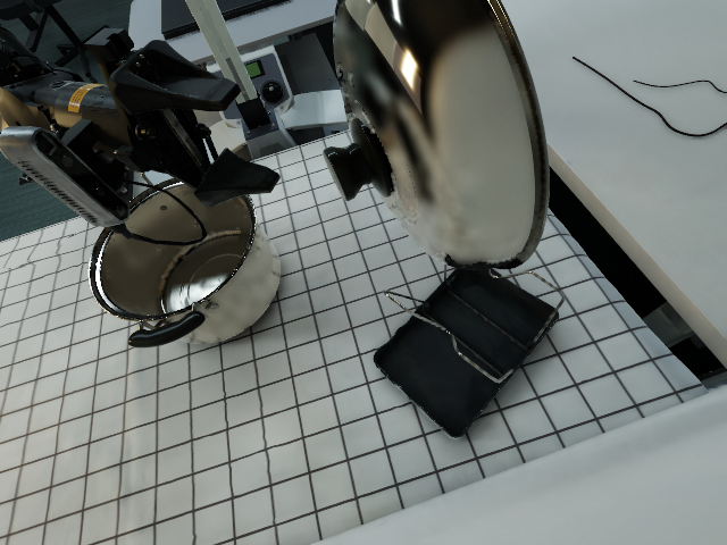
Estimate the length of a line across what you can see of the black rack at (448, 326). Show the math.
Actual size ≈ 18.9 cm
Edges: (400, 390), (498, 272)
Size in pixels = sqrt((498 - 400)^2 + (390 - 272)^2) = 153 px
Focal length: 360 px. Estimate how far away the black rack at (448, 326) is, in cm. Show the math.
Depth = focal length * actual size / size in pixels = 360 * 18.9 / 153 = 44.5 cm
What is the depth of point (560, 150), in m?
0.61
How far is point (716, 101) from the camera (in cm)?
60.8
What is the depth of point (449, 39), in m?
0.15
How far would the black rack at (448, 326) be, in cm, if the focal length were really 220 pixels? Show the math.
Depth = focal length * actual size / size in pixels = 220 * 18.9 / 153 = 27.2 cm
